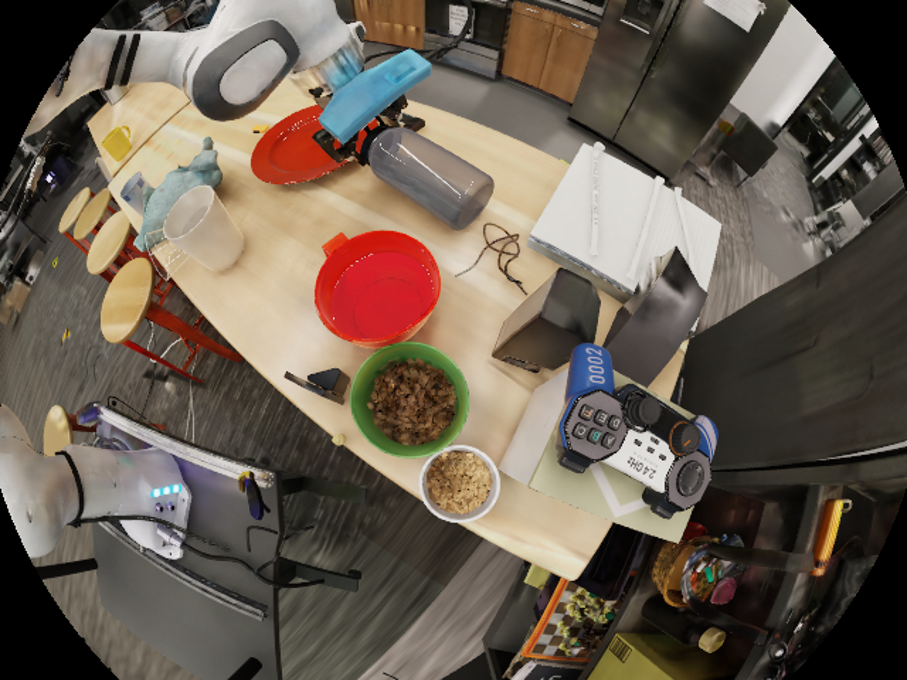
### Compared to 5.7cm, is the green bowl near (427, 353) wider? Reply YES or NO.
YES

